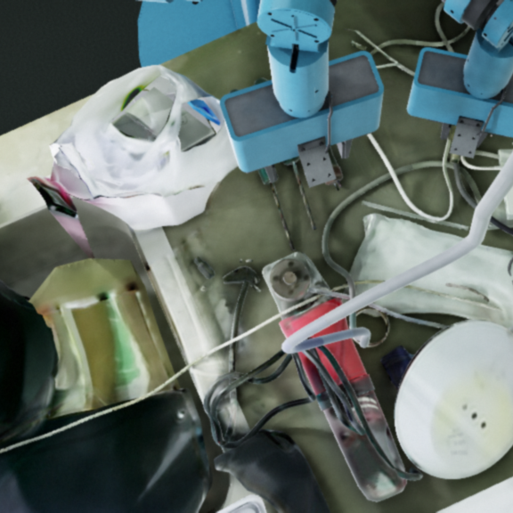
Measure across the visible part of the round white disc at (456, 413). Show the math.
True size ≈ 18.4 cm
Opposite edges: (427, 472), (501, 325)
Size in pixels = √((501 − 427)² + (472 − 325)²) = 165 px
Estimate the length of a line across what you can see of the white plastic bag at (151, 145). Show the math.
True size ≈ 17.6 cm
Opposite edges: (102, 209), (198, 85)
Size in pixels = √((198 − 102)² + (209 − 85)²) = 157 px
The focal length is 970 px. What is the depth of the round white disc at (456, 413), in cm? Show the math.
Depth = focal length × true size ÷ size in pixels = 970 × 18.4 ÷ 165 = 108.2 cm
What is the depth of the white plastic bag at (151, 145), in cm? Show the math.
Depth = focal length × true size ÷ size in pixels = 970 × 17.6 ÷ 157 = 108.7 cm
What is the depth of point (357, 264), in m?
1.140
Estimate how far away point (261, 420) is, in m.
1.096
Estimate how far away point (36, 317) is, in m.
1.109
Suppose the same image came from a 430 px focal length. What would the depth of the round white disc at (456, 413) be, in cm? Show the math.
Depth = focal length × true size ÷ size in pixels = 430 × 18.4 ÷ 165 = 48.0 cm
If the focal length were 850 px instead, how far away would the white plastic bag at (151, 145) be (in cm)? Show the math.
Depth = focal length × true size ÷ size in pixels = 850 × 17.6 ÷ 157 = 95.3 cm
